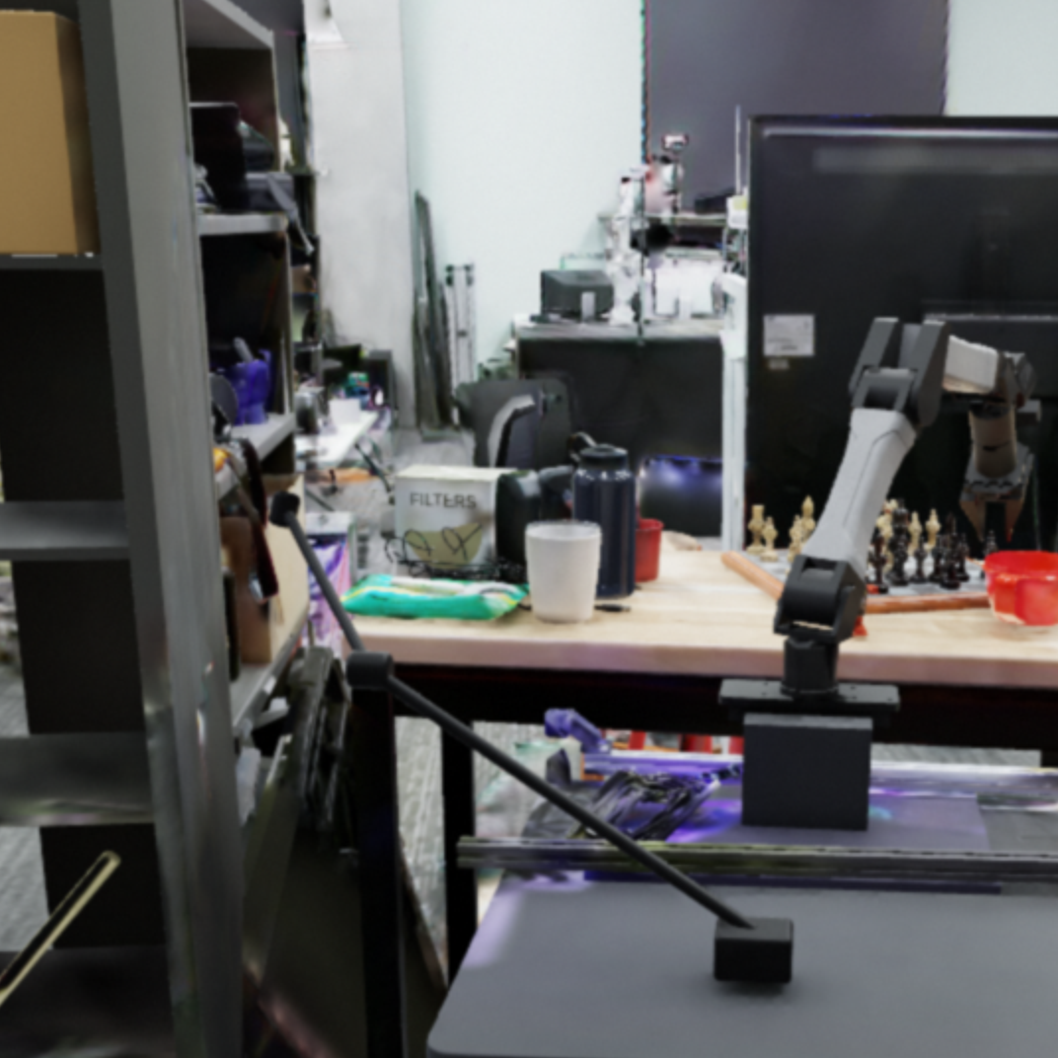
The white cup at pixel <565, 553>: how wide? Reply in plain English. -> Edge to edge, the white cup at pixel <565, 553> spans 0.09 metres.
How far from the red bowl at pixel <1055, 581> is the white cup at pixel <565, 553>? Reply in plain English. -> The straight-line distance between the white cup at pixel <565, 553> and the red bowl at pixel <1055, 581> is 0.66 metres.
Looking at this photo, what's the depth of the red bowl at pixel <1055, 581>? Reply in plain English. -> The red bowl at pixel <1055, 581> lies at roughly 2.14 metres from the camera.
